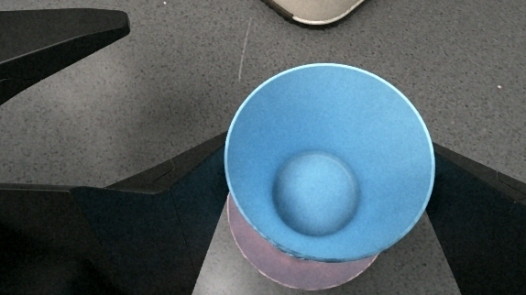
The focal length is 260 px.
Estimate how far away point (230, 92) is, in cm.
27.8
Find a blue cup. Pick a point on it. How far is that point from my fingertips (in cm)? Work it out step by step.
Where the fingertips would meet: pixel (319, 145), depth: about 11.4 cm
Blue cup: pixel (336, 185), depth: about 16.7 cm
Forward = object depth - fingertip depth = 16.7 - 11.4 = 5.3 cm
Right of the fingertips: about 1.5 cm
Down from the fingertips: about 2.3 cm
Straight-line distance = sqrt(forward^2 + right^2 + down^2) = sqrt(5.3^2 + 1.5^2 + 2.3^2) = 6.0 cm
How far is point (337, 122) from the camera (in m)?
0.14
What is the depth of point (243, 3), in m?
0.32
